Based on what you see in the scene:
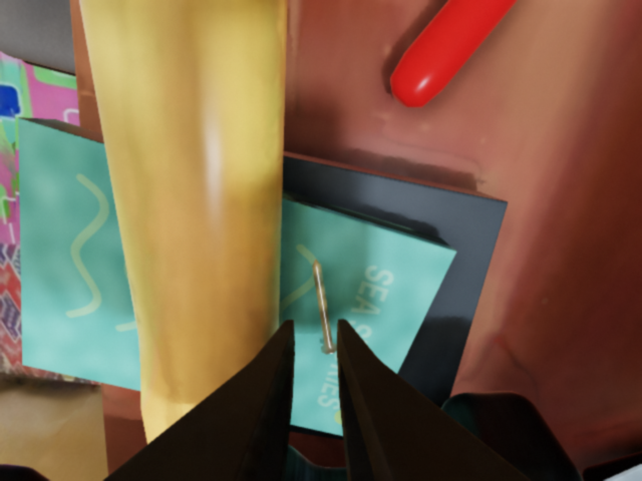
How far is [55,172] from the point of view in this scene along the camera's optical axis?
119mm

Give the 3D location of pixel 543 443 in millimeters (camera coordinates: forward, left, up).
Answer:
(113, -80, -73)

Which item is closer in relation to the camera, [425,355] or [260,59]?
[260,59]

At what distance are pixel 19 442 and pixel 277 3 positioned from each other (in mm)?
1494

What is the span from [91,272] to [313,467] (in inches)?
5.49

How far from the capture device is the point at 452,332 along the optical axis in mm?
166

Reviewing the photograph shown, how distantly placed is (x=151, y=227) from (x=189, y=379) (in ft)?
0.186

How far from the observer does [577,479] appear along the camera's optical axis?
4.14 inches

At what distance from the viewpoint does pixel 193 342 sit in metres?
0.102

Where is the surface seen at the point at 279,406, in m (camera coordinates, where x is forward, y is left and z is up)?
(0.094, 0.012, -0.050)

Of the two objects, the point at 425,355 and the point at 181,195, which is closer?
the point at 181,195

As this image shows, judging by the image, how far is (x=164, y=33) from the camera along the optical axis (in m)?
0.066

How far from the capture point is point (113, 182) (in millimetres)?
86

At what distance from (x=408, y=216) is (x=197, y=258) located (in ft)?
0.315

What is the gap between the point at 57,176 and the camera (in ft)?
0.393

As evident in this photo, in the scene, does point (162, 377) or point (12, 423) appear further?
point (12, 423)

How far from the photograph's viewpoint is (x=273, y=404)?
69 mm
